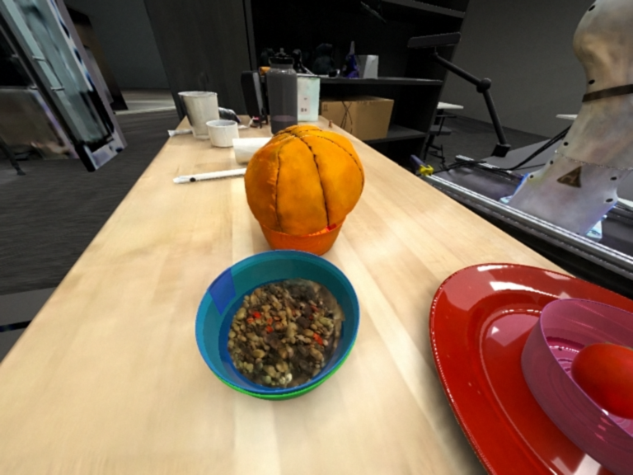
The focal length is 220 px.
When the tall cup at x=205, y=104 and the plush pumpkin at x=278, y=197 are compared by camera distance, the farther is the tall cup.
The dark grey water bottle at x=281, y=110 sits 0.690 m from the camera.
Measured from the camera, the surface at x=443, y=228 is 0.356 m away.
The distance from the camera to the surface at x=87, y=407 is 0.157 m.
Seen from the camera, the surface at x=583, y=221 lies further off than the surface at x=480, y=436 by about 0.299 m.
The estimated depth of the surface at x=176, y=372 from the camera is 0.177 m.
